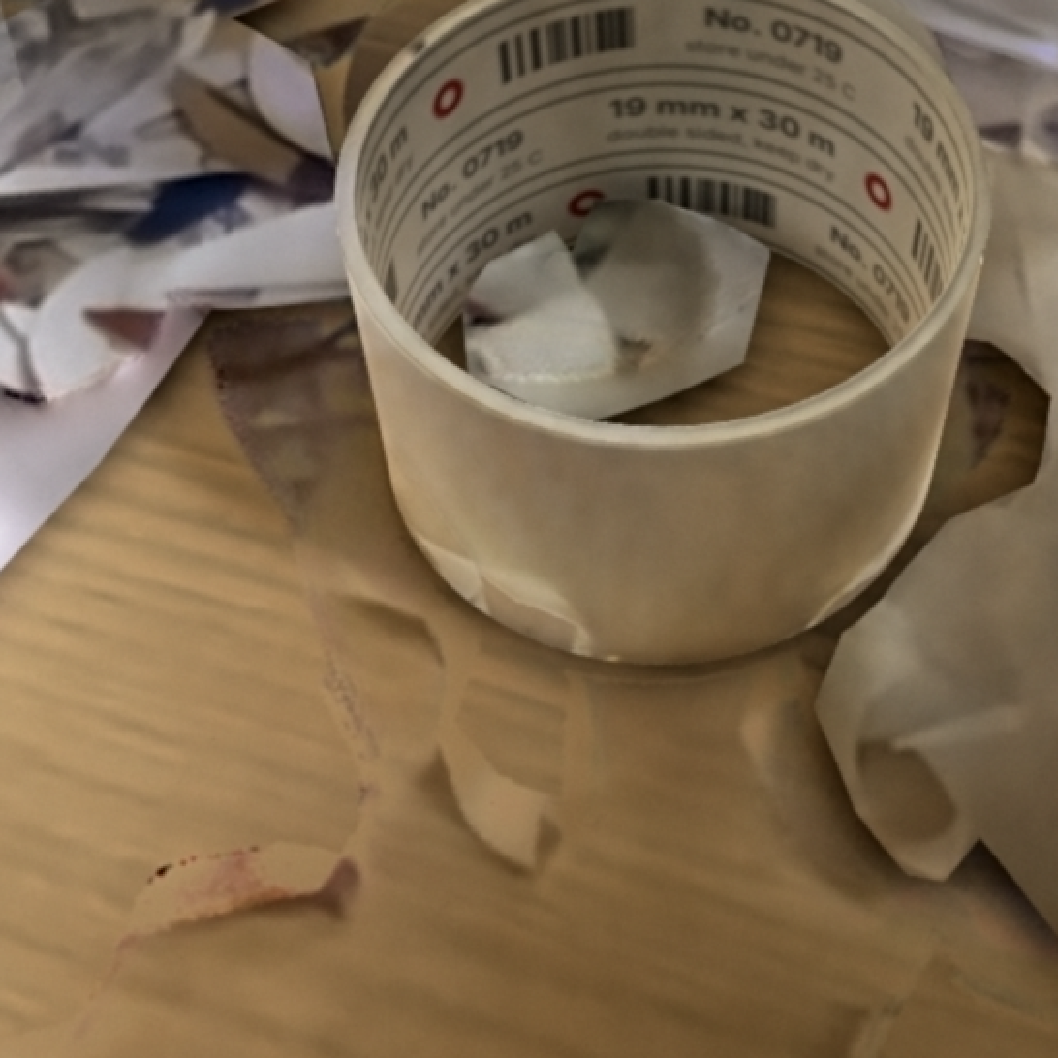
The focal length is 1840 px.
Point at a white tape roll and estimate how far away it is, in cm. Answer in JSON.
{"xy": [495, 95], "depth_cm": 27.6}
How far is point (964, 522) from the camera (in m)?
0.27
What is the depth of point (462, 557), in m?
0.26
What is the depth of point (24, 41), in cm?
32.7
